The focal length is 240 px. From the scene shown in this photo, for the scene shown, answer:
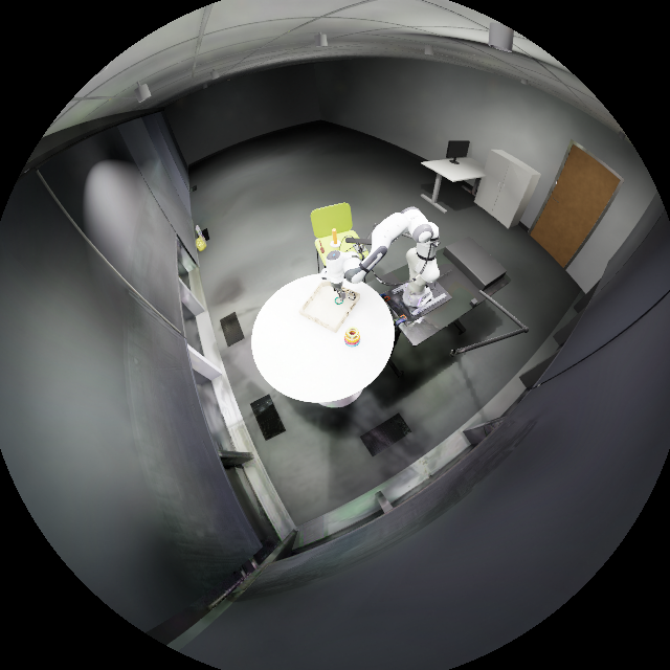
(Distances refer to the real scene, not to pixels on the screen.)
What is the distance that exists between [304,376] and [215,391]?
1635mm

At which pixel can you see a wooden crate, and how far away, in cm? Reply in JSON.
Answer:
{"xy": [318, 311], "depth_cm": 157.1}

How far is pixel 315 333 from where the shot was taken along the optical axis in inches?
59.16

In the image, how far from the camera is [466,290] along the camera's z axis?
1700 millimetres

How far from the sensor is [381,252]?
1.08m

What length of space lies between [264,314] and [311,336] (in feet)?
1.25

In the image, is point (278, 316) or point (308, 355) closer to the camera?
point (308, 355)

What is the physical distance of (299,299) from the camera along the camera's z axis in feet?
5.35

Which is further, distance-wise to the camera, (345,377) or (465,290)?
(465,290)

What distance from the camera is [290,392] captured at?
134.7 cm

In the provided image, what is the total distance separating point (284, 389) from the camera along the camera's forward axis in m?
1.35

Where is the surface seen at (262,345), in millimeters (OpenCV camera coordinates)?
(-461, 70, 1497)

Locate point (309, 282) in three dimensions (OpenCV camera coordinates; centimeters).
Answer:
(-18.2, -37.5, 169.4)

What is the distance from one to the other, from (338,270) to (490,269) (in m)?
1.36

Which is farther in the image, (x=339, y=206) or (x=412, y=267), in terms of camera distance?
(x=339, y=206)

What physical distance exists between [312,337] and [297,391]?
342mm

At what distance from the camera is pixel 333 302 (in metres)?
1.59

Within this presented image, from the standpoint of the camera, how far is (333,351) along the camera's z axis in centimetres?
143.8
